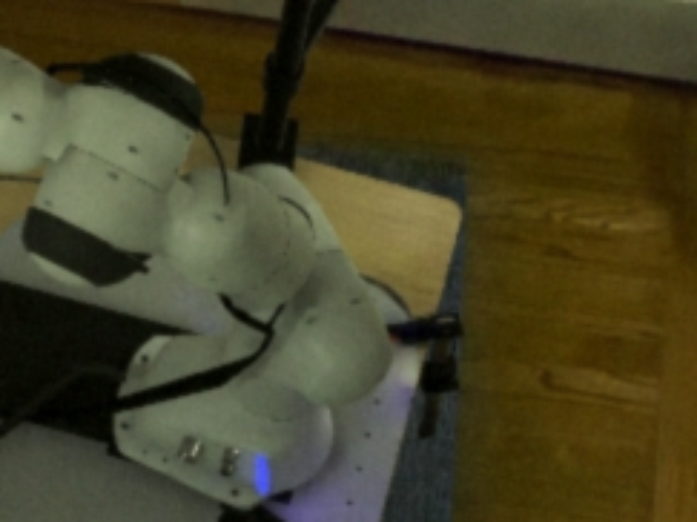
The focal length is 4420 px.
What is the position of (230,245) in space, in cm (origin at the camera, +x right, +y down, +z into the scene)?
(-10.6, -1.4, 397.3)

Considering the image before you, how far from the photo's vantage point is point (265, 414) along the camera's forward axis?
4388mm

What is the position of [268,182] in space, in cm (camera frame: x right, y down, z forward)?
(-7.7, -7.6, 423.2)

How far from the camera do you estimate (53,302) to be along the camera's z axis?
458.5cm

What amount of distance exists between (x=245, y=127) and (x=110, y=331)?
281mm

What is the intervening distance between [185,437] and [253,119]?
406mm

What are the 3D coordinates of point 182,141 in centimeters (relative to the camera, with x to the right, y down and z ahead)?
(-14.9, -10.7, 396.7)

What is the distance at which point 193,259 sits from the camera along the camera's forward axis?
156.73 inches

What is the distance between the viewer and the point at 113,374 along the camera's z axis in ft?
14.800

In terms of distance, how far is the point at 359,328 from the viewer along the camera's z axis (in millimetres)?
4183

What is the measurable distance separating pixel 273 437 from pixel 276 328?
0.255m

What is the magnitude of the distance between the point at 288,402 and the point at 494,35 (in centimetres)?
145.4

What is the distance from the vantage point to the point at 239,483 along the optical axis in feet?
14.779

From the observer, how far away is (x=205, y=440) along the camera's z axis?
4.461 meters

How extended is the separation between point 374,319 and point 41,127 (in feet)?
1.418

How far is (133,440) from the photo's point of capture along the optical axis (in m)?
4.514

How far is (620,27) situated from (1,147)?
1.867 meters

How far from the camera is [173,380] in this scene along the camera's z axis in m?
4.471
